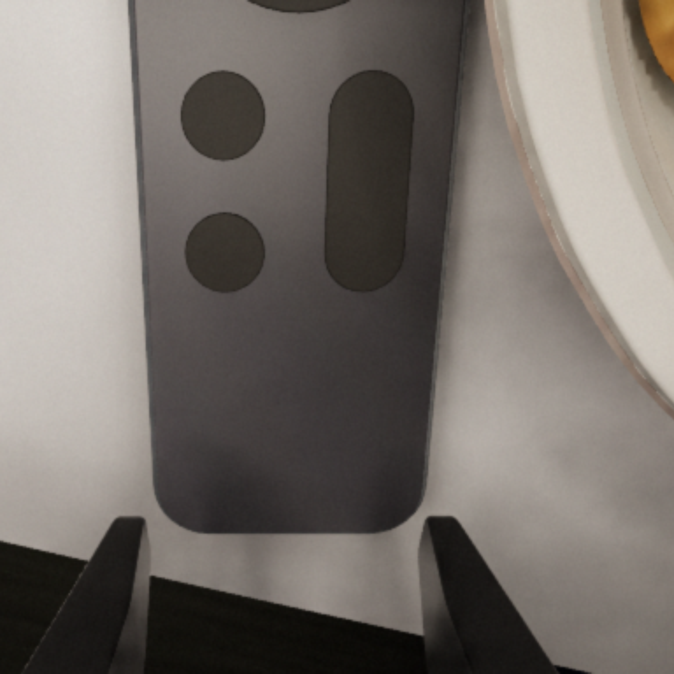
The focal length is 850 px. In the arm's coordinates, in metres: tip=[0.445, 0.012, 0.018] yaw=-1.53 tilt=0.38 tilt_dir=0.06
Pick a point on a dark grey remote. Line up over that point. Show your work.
Dark grey remote: at (316, 292)
Going straight down, the gripper lands at: (282, 456)
Offset right in the image ≈ 0.004 m
Offset up in the image ≈ 0.030 m
Image right, in the arm's axes = (cos(yaw), sin(yaw)) = (cos(-1.53), sin(-1.53)) = (0.041, -0.999)
Image up, in the arm's axes = (-sin(yaw), cos(yaw)) = (0.999, 0.041)
Move = offset right × image right + offset up × image up = 0.004 × (0.041, -0.999) + 0.030 × (0.999, 0.041) = (0.030, -0.003) m
New position = tip + move = (0.445, 0.012) + (0.030, -0.003) = (0.475, 0.009) m
Distance to move = √(0.030² + (-0.003)²) = 0.030 m
Lined up before the move (within 0.02 m)? 0.030 ≥ 0.02, so no
